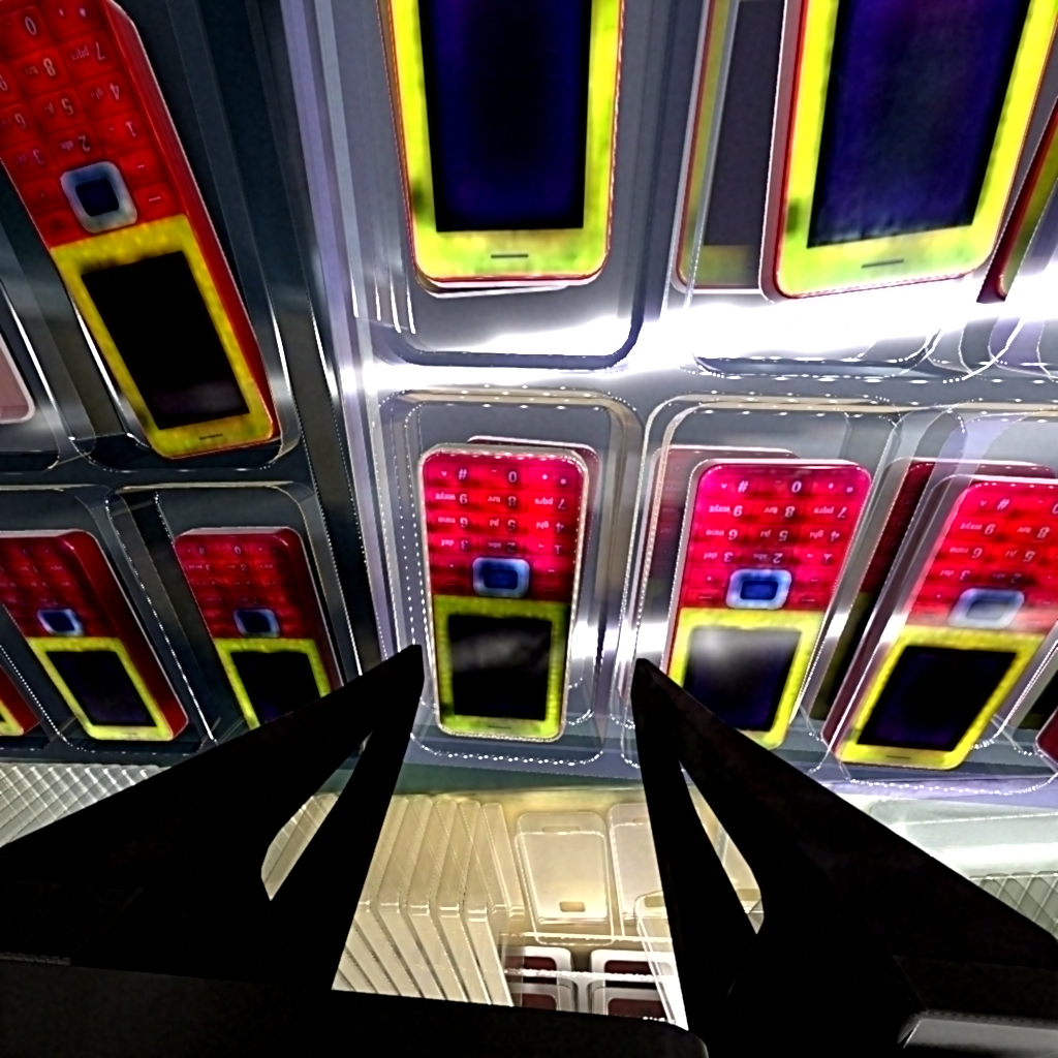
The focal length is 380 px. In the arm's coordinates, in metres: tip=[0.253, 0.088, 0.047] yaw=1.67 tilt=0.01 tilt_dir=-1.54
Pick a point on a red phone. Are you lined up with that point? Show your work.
Red phone: pixel (507, 540)
Spot straight below the gripper: (532, 608)
Offset right in the image ≈ -0.009 m
Offset up in the image ≈ 0.026 m
Image right, in the arm's axes = (cos(yaw), sin(yaw)) = (cos(1.67), sin(1.67)) = (-0.099, 0.995)
Image up, in the arm's axes = (-sin(yaw), cos(yaw)) = (-0.995, -0.099)
Move = offset right × image right + offset up × image up = -0.009 × (-0.099, 0.995) + 0.026 × (-0.995, -0.099) = (-0.025, -0.012) m
Target = tip + move = (0.253, 0.088) + (-0.025, -0.012) = (0.228, 0.076) m
Distance to move = √((-0.025)² + (-0.012)²) = 0.028 m
Lined up (within 0.02 m)? 0.028 ≥ 0.02, so no
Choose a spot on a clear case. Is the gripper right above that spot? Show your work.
Clear case: pixel (497, 880)
Spot straight below the gripper: (532, 608)
Offset right in the image ≈ -0.016 m
Offset up in the image ≈ -0.235 m
Image right, in the arm's axes = (cos(yaw), sin(yaw)) = (cos(1.67), sin(1.67)) = (-0.099, 0.995)
Image up, in the arm's axes = (-sin(yaw), cos(yaw)) = (-0.995, -0.099)
Move = offset right × image right + offset up × image up = -0.016 × (-0.099, 0.995) + (-0.235) × (-0.995, -0.099) = (0.235, 0.007) m
Target = tip + move = (0.253, 0.088) + (0.235, 0.007) = (0.488, 0.095) m
Distance to move = √(0.235² + 0.007²) = 0.235 m
Lined up (within 0.02 m)? 0.235 ≥ 0.02, so no
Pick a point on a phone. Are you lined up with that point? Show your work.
Phone: pixel (78, 639)
Spot straight below the gripper: (532, 608)
Offset right in the image ≈ -0.220 m
Offset up in the image ≈ -0.047 m
Image right, in the arm's axes = (cos(yaw), sin(yaw)) = (cos(1.67), sin(1.67)) = (-0.099, 0.995)
Image up, in the arm's axes = (-sin(yaw), cos(yaw)) = (-0.995, -0.099)
Move = offset right × image right + offset up × image up = -0.220 × (-0.099, 0.995) + (-0.047) × (-0.995, -0.099) = (0.069, -0.214) m
Target = tip + move = (0.253, 0.088) + (0.069, -0.214) = (0.322, -0.126) m
Distance to move = √(0.069² + (-0.214)²) = 0.225 m
Lined up (within 0.02 m)? 0.225 ≥ 0.02, so no
